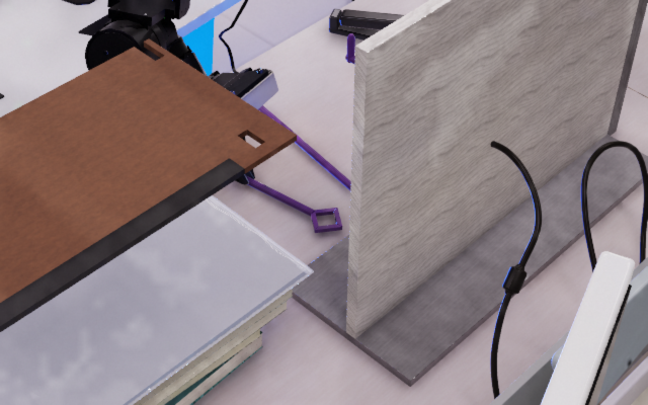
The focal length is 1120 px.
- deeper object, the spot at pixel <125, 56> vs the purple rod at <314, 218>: The purple rod at <314, 218>.
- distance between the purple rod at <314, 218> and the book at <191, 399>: 25 centimeters.
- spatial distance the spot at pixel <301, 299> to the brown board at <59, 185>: 29 centimeters.
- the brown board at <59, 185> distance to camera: 87 centimeters.
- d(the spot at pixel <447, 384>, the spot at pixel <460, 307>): 8 centimeters.
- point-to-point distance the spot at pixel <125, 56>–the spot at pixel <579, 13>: 42 centimeters.
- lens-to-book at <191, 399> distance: 99 centimeters.
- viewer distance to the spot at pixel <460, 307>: 106 centimeters.
